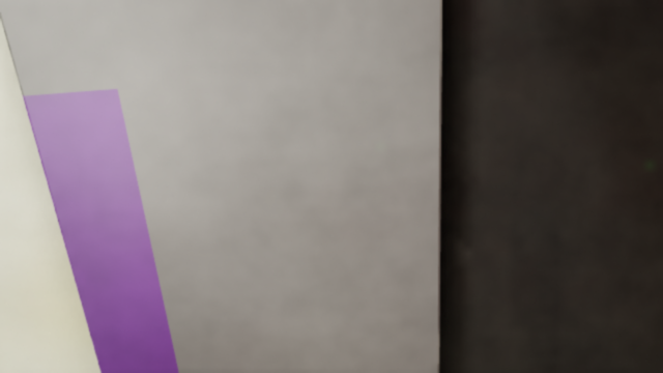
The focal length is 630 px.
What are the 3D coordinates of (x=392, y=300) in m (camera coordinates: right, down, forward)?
(0.008, 0.014, 0.079)

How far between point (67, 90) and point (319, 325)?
40 mm

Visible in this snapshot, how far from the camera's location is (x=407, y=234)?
0.246 ft

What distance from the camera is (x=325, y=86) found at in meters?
0.07

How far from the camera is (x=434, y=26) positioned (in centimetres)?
6.5

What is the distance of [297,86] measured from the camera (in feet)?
0.22

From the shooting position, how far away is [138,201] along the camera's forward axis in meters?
0.07

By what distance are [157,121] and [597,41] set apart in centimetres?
5.1

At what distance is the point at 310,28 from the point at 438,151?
20 mm

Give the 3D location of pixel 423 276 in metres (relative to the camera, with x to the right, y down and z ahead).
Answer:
(0.011, 0.011, 0.077)

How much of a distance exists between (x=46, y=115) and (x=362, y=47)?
34 millimetres

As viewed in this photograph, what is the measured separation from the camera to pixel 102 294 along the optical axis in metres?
0.08

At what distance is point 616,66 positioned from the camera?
0.248ft

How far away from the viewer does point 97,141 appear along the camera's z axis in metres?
0.07

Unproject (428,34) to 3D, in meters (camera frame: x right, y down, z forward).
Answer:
(0.010, -0.016, 0.065)

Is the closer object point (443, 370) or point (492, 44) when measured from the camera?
point (492, 44)

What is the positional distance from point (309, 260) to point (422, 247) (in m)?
0.01

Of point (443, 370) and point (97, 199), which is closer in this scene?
point (97, 199)

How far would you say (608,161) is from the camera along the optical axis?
8.1 centimetres
